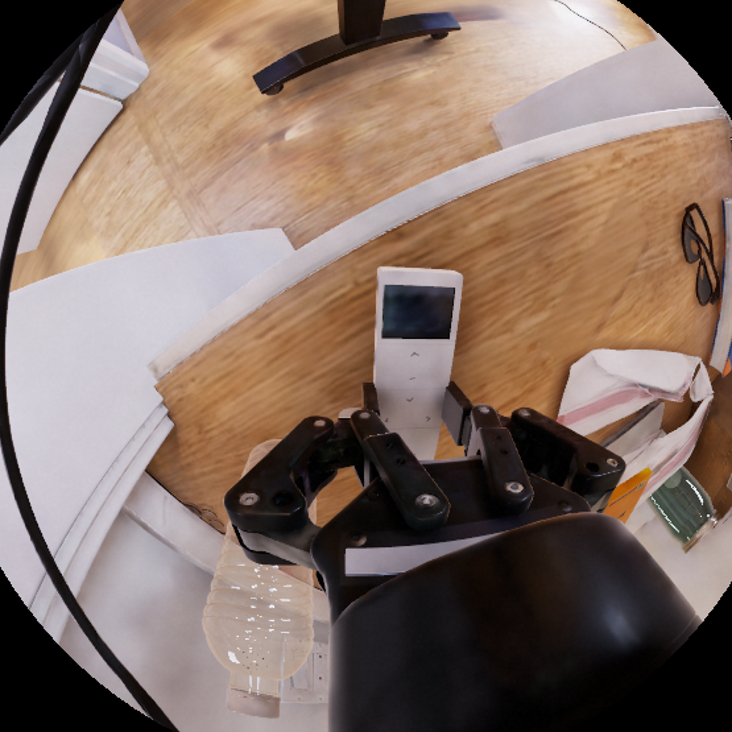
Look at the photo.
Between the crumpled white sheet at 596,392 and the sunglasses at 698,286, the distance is 7.8 inches.
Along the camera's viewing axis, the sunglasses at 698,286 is 6.5 inches out.
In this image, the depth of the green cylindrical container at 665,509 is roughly 10.2 inches.
